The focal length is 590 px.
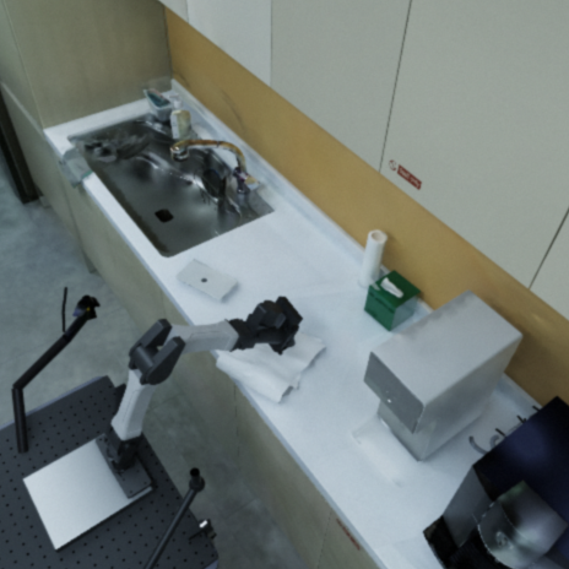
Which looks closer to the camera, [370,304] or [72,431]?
[72,431]

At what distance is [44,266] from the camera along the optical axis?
3151 millimetres

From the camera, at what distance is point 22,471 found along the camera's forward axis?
5.227 ft

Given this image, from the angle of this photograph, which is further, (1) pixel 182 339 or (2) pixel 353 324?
(2) pixel 353 324

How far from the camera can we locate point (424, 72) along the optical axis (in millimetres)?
1053

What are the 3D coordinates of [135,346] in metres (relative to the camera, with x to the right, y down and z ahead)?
(-0.342, 0.143, 1.377)

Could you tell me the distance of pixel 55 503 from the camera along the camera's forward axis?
1.512 metres

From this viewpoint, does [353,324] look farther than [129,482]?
Yes

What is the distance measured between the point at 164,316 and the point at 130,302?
1.551 feet

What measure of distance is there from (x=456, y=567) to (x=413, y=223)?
92.4 cm

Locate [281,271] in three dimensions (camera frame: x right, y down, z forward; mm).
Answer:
(-10, -43, 2001)

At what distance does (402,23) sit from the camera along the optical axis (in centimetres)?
104.8

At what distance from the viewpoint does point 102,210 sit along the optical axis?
7.312ft

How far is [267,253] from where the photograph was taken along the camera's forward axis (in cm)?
205.8

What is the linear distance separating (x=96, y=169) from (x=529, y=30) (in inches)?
84.09

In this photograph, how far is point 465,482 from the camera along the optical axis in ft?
4.118

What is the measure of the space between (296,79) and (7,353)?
2.062 meters
